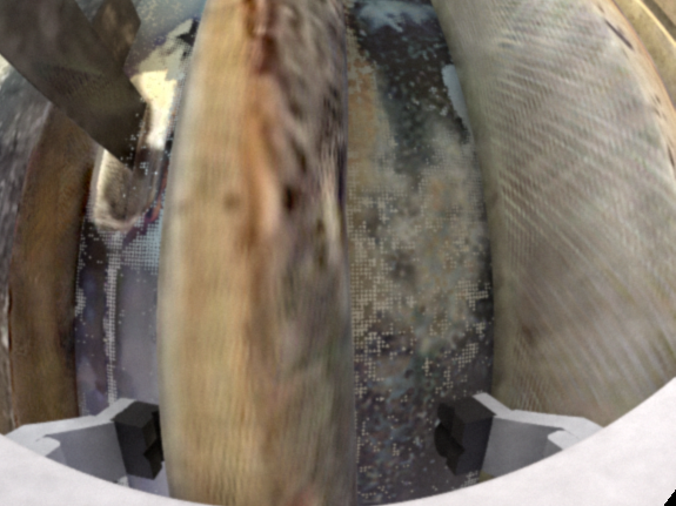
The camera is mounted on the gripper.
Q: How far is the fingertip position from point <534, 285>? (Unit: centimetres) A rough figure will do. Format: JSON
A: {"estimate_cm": 12}
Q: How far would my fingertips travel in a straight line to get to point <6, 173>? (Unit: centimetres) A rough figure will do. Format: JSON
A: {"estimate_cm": 19}
